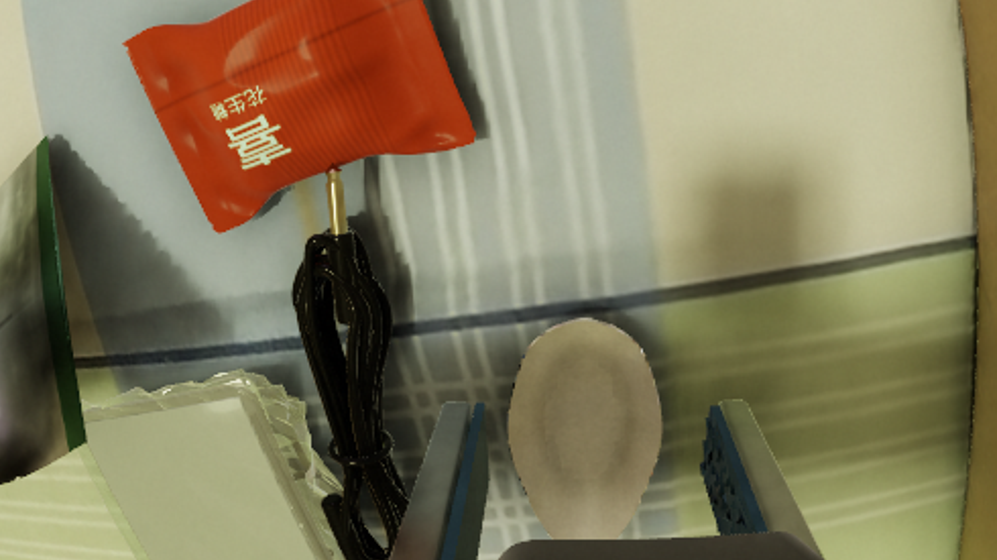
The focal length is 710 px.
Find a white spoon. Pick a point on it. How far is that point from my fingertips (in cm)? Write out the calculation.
Where the fingertips would meet: at (595, 442), depth ≈ 14.8 cm
White spoon: at (554, 440), depth ≈ 16.2 cm
Ahead = object depth − fingertip depth = 16.2 − 14.8 = 1.4 cm
Right of the fingertips ≈ -0.9 cm
Down from the fingertips ≈ 0.3 cm
Total distance = √(ahead² + right² + down²) = √(1.4² + (-0.9)² + 0.3²) = 1.7 cm
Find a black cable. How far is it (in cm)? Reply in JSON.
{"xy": [363, 361], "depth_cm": 14.2}
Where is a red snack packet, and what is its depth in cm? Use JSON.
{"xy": [277, 64], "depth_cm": 12.1}
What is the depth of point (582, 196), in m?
0.148
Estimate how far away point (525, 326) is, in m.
0.157
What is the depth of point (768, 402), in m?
0.162
